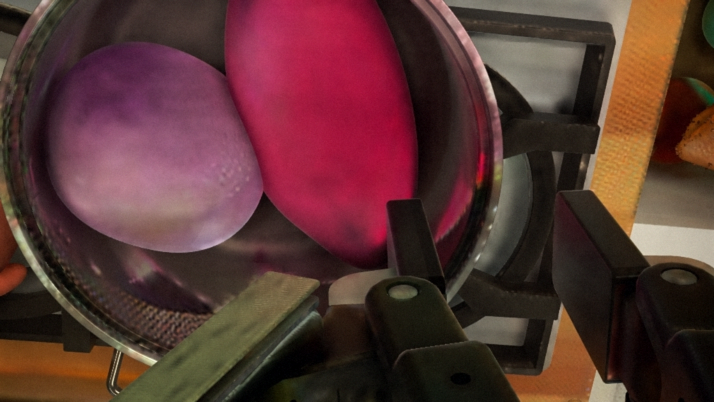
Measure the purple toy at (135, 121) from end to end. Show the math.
Real span ≈ 6.0 cm
Endpoints: (106, 46), (185, 252)
Span in the image = √((185 - 106)² + (252 - 46)²) = 221 px
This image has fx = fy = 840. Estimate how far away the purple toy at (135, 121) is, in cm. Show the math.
Depth = focal length × real span / span in the image = 840 × 6.0 / 221 = 22.8 cm
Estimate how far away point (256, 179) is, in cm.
23.6
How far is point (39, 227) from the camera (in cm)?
22.1
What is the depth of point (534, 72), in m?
0.293
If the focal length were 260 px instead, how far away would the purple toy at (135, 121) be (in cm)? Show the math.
Depth = focal length × real span / span in the image = 260 × 6.0 / 221 = 7.1 cm
